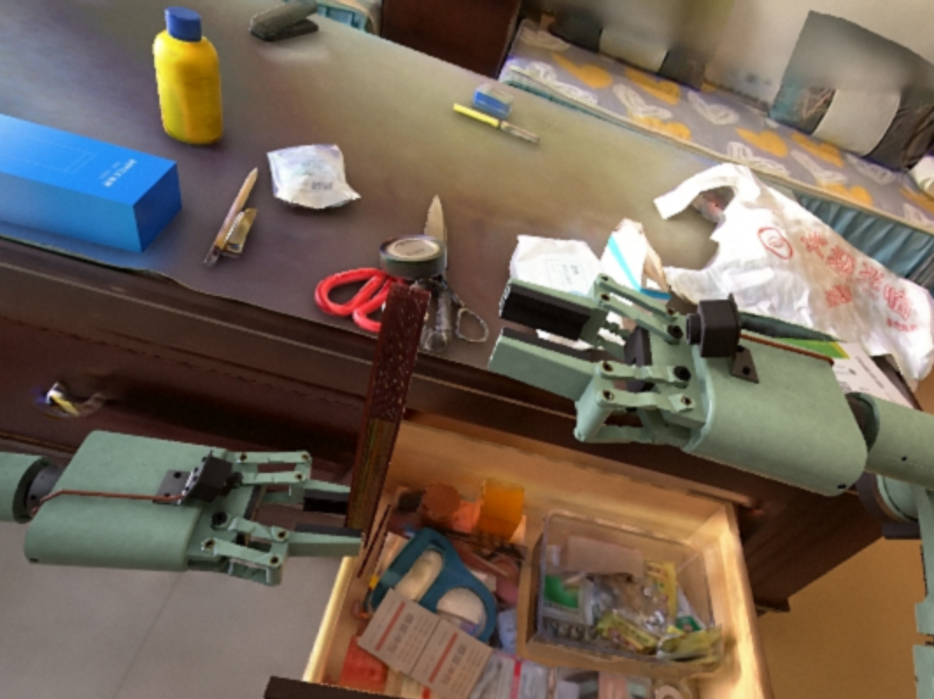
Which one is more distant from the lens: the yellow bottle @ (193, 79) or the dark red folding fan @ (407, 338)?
the yellow bottle
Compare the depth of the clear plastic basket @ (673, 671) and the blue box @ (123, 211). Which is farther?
the clear plastic basket
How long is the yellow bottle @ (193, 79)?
0.101 m
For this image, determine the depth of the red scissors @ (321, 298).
0.505 m
